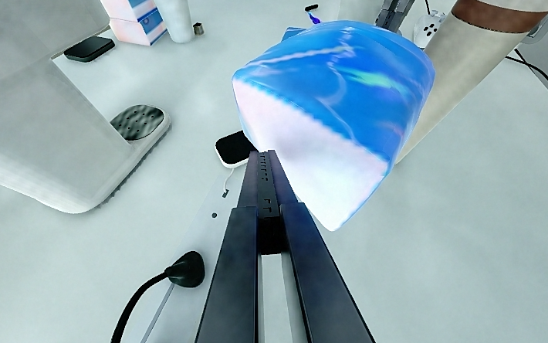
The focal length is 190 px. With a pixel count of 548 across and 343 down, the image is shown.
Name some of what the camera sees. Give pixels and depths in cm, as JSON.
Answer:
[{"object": "black plug", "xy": [184, 276], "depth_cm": 19.2}, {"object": "white drink cup", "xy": [174, 7], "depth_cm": 44.2}, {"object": "tissue pack", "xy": [342, 103], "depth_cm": 8.0}, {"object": "flat black box", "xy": [89, 49], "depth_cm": 45.0}]

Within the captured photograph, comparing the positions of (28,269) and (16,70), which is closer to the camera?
(16,70)

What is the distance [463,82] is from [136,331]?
0.406 m

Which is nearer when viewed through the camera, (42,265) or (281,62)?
(281,62)

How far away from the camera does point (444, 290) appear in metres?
0.223

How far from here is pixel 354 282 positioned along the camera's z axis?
8.77 inches

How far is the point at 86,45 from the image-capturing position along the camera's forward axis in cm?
45.7

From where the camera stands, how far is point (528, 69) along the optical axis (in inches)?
19.79

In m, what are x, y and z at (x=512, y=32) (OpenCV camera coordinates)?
(0.186, -0.110, 0.151)

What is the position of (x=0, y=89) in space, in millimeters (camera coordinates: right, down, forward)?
(-218, -65, 144)

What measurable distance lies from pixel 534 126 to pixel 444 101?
37.6 centimetres

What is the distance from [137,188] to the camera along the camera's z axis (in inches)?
10.74

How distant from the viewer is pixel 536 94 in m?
0.441

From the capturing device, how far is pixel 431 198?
0.939 feet

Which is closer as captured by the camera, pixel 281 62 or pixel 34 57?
pixel 281 62

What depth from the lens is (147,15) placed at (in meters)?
0.460

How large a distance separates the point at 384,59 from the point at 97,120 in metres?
0.295

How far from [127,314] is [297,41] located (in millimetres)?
213
